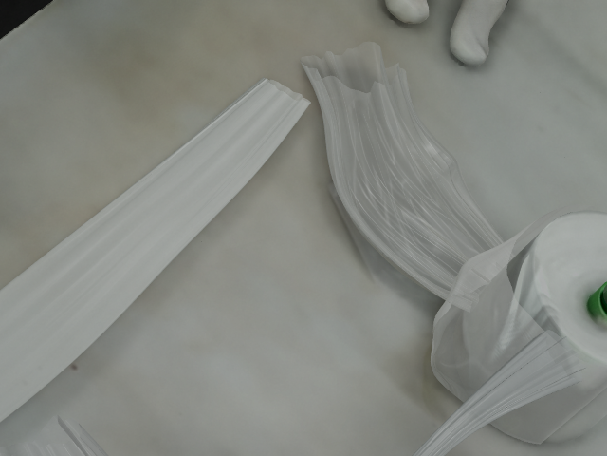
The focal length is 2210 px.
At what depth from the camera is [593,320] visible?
1.495 meters

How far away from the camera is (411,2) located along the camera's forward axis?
168.6 cm

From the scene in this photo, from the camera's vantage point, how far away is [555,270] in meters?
1.492

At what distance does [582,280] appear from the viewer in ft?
4.941

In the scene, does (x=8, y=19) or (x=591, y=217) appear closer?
(x=591, y=217)

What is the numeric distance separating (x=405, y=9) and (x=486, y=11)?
0.069m

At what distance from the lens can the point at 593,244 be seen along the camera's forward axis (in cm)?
151.8

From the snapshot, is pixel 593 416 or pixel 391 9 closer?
pixel 593 416

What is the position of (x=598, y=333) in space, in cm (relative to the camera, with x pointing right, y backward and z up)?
(19.9, -148.8, -7.1)

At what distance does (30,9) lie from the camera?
198.3cm

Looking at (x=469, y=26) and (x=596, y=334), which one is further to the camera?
(x=469, y=26)

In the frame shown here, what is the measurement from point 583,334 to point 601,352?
0.70 inches

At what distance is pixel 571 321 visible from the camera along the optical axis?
1.476 m

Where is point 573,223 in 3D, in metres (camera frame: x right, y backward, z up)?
(0.185, -1.512, 0.003)

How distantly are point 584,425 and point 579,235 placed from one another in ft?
0.446

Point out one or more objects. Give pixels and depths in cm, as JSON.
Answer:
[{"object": "translucent plastic bag", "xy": [515, 388], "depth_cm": 134.8}, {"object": "clear plastic bag", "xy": [396, 194], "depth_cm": 155.5}, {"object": "knife", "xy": [477, 32], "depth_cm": 170.1}]

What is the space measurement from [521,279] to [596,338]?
64mm

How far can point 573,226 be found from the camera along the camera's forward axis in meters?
1.512
